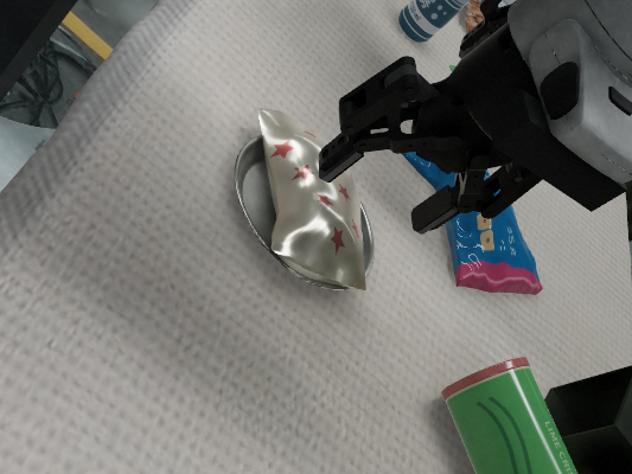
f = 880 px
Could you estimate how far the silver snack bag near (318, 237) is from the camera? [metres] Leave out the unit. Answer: 0.634
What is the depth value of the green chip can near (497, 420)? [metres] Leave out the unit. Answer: 0.647
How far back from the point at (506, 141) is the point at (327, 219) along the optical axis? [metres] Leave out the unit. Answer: 0.165
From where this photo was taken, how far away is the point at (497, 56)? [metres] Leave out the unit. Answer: 0.522
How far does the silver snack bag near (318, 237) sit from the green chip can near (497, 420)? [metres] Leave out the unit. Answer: 0.188
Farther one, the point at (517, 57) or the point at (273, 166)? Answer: point at (273, 166)
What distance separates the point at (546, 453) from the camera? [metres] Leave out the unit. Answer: 0.637
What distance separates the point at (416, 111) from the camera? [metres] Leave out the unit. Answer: 0.572
